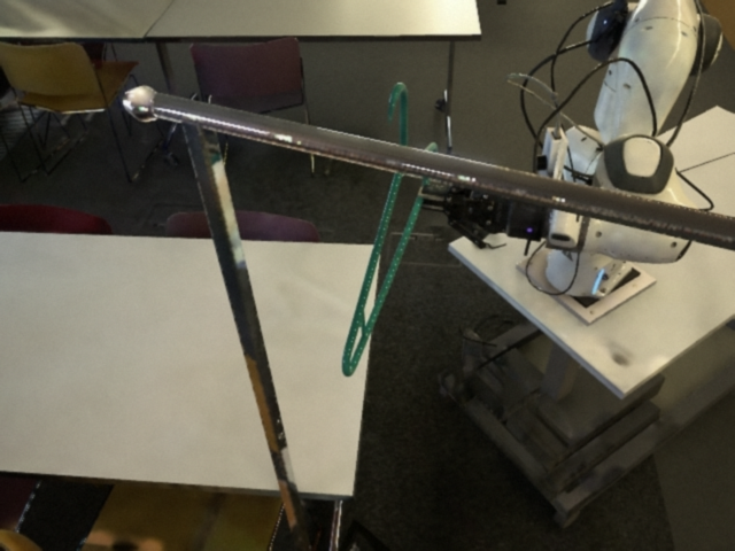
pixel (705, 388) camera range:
6.8 ft
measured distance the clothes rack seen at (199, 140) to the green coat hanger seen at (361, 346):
0.9 ft
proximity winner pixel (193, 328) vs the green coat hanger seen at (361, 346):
the green coat hanger seen at (361, 346)
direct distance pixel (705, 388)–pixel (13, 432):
6.6 ft
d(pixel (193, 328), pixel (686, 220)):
4.2 ft
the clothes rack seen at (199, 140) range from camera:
2.1 ft
